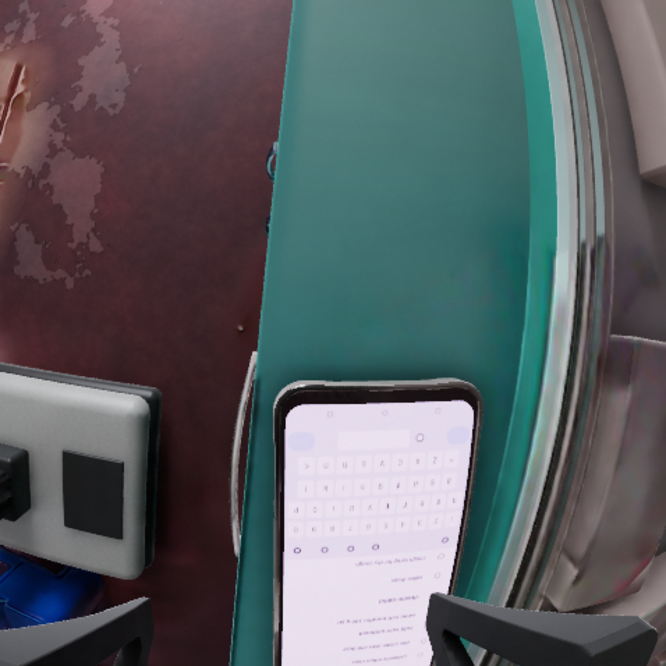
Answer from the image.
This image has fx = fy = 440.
Lateral offset direction of point (368, 647) relative to the TCP: left or right?
right
Is point (349, 560) to the gripper's left or to its right?
right
How far to the left or right of where the gripper is pointing is point (304, 649)?
8 millimetres to the right
With 80 millimetres more along my pointing direction, would I still be short of point (349, 560)?
no
For alignment with point (368, 647), how much vertical motion in the tool frame does the gripper need?
45 millimetres down
